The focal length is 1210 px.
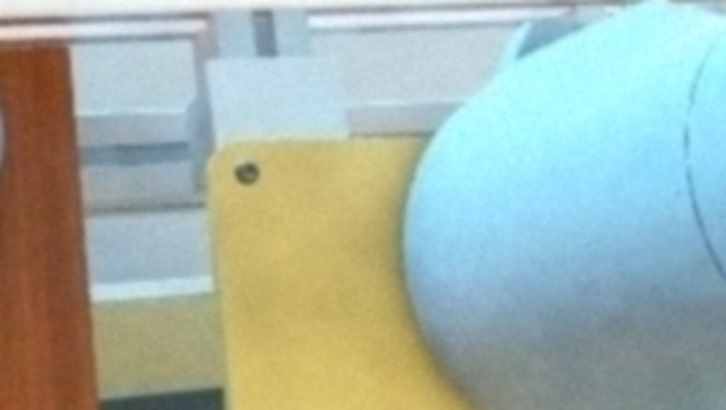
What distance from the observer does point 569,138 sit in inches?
14.82

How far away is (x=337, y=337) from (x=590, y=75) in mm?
123

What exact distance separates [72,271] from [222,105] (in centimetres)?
8.5

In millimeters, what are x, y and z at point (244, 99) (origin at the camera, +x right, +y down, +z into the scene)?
(-43, -38, 438)

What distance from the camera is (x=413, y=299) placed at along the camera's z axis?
436mm

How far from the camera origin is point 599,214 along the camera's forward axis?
354 millimetres

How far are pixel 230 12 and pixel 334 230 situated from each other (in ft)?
0.301

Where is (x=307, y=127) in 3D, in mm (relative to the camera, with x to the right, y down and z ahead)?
(-21, -29, 446)

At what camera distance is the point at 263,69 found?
0.444m

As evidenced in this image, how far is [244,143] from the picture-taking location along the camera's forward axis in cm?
42.6

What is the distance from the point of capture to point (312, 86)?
1.475 ft

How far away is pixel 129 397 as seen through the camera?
3.307ft

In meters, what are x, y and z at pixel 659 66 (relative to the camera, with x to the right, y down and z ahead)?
(0.083, -0.039, 0.353)

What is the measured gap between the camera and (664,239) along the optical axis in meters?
0.330

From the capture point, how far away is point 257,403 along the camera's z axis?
40.9cm
